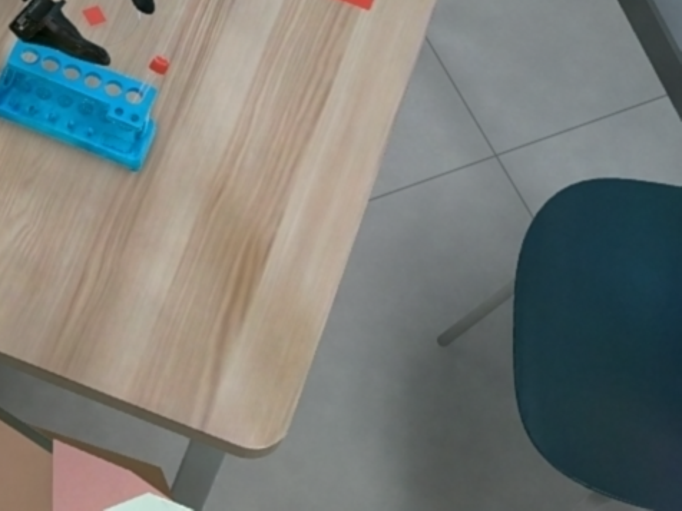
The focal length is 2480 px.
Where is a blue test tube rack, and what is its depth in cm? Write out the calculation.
Pixel: (43, 95)
Endpoints: (0, 73), (154, 133)
Apparent size = sqrt((154 - 0)^2 + (133 - 73)^2) = 165 px
Physical size ≈ 16.6 cm
Depth = focal length * physical size / apparent size = 2480 * 16.6 / 165 = 249.5 cm
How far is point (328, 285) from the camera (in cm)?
244.0
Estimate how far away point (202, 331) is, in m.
2.394
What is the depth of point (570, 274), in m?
2.826
